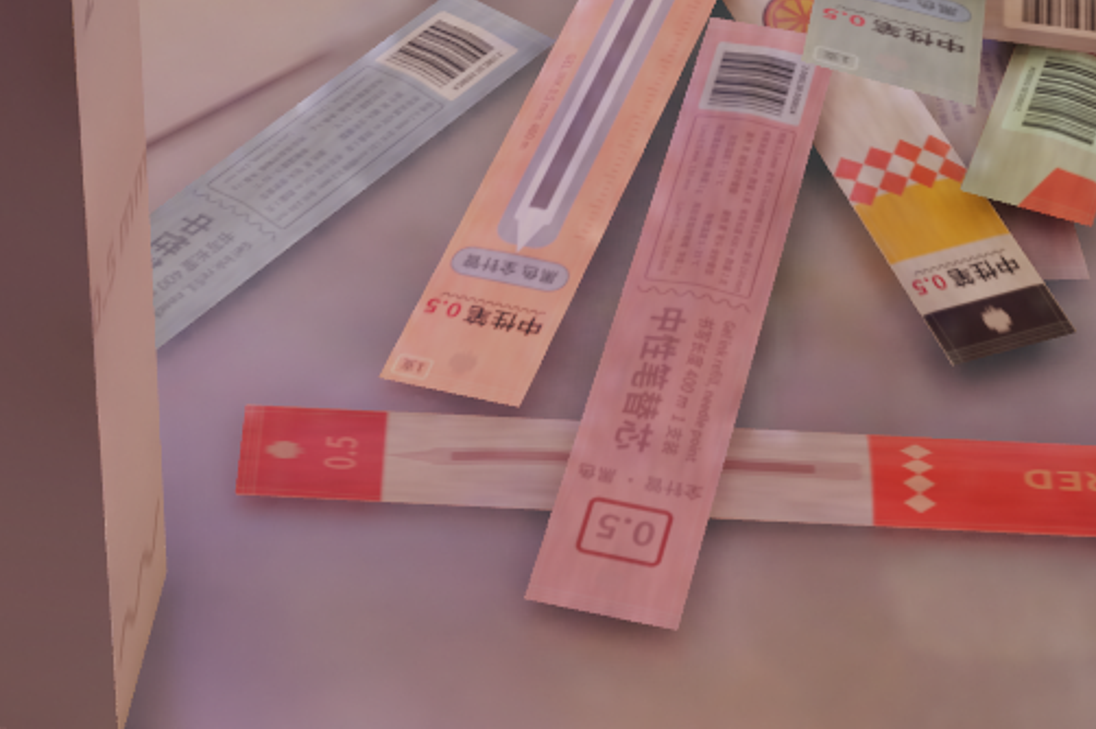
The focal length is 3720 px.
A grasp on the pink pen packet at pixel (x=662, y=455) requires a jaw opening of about 1.1 in.
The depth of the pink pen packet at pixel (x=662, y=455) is 27.2 in.
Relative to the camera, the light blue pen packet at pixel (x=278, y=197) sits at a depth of 29.6 in.
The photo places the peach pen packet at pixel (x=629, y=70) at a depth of 30.7 in.
